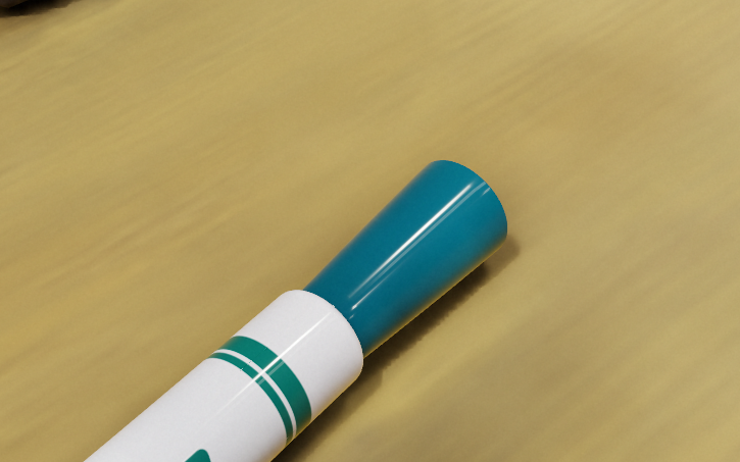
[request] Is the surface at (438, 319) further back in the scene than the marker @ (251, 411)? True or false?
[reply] True.
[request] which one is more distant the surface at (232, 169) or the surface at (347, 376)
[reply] surface at (232, 169)
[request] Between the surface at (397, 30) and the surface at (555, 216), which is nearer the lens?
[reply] surface at (555, 216)
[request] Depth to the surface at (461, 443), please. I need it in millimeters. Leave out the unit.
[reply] 215
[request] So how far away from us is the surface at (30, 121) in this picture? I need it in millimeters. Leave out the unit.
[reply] 288
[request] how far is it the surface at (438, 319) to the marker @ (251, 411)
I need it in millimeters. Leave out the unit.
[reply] 43
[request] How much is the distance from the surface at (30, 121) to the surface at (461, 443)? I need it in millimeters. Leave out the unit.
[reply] 120
